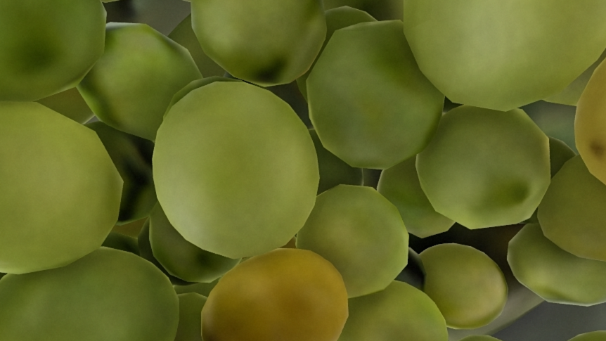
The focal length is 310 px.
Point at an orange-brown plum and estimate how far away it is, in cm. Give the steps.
Location: (263, 318)
Endpoints: (202, 338), (346, 291)
Size in the image = √((346 − 202)² + (338 − 291)²) = 151 px
Actual size ≈ 3.4 cm
Depth = focal length × actual size ÷ size in the image = 310 × 3.4 ÷ 151 = 7.0 cm
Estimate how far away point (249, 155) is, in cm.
5.6
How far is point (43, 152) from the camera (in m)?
0.060
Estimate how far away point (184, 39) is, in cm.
12.2
